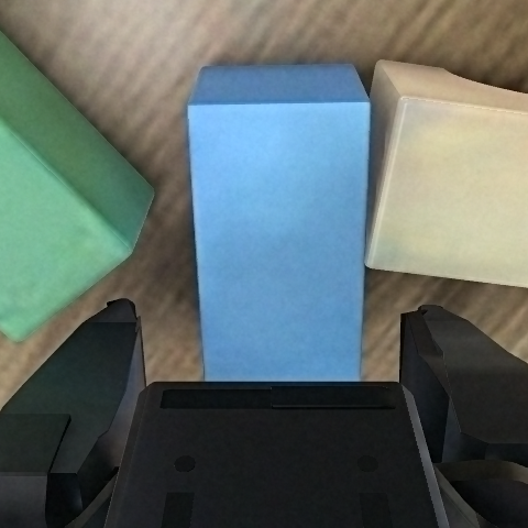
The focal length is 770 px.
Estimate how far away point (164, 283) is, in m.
0.16
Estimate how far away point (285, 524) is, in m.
0.06
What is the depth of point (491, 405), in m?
0.11
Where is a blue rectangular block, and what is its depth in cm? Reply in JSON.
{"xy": [253, 216], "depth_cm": 12.7}
